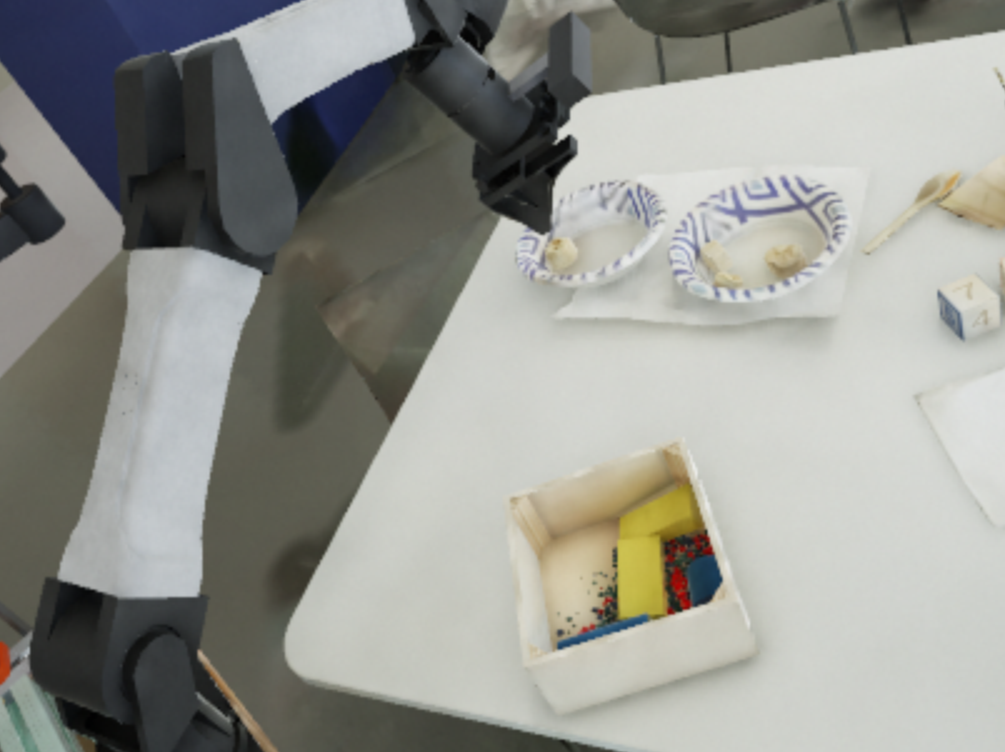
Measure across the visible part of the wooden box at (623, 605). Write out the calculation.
Real span ≈ 14.4 cm
Edges: (578, 469), (650, 686)
Span in the image = √((650 - 578)² + (686 - 469)²) = 229 px
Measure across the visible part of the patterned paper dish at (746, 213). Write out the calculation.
Real span ≈ 15.2 cm
Edges: (670, 268), (847, 209)
Span in the image = √((847 - 670)² + (268 - 209)²) = 187 px
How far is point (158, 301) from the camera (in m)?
0.55
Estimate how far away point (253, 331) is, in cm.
249.6
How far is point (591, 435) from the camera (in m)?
0.76
